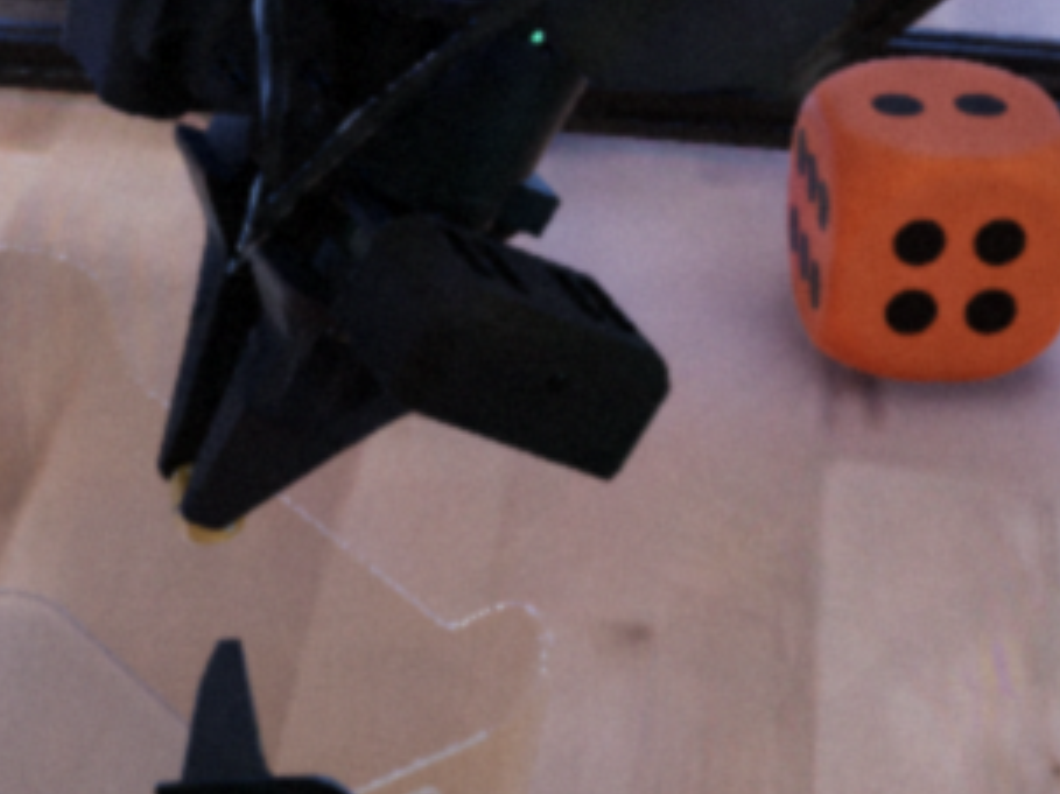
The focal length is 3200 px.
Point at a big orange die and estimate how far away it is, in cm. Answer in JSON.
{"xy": [879, 271], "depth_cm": 99.9}
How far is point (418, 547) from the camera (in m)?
0.934
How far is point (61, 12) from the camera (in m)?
1.241
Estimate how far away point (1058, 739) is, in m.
0.862
